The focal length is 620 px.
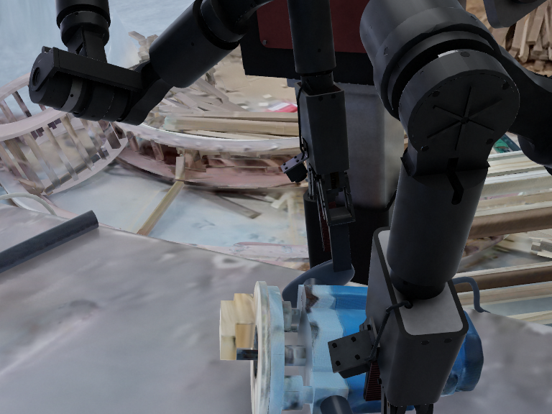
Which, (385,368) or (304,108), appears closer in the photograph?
(385,368)

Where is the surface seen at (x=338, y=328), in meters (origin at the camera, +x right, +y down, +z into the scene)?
(0.068, 0.132, 0.677)

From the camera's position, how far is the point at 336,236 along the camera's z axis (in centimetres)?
76.2

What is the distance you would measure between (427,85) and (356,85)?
2.110 ft

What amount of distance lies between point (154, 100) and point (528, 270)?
4.641 ft

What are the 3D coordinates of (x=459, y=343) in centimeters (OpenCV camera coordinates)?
(11.7, 8.7, 39.9)

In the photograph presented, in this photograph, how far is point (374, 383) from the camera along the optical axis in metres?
0.580

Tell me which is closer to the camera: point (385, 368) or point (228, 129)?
point (385, 368)

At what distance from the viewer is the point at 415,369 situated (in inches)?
16.46

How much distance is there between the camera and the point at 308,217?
112.7 cm

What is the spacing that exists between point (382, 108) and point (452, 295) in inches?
23.24

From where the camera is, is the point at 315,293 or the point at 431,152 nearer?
the point at 431,152

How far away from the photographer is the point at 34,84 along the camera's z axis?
77.4 centimetres

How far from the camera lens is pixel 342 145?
2.328 feet

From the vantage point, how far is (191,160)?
2.674m

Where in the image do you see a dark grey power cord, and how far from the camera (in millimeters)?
[457, 280], 776 millimeters

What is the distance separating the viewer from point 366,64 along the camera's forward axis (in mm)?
910

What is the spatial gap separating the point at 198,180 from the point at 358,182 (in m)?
1.591
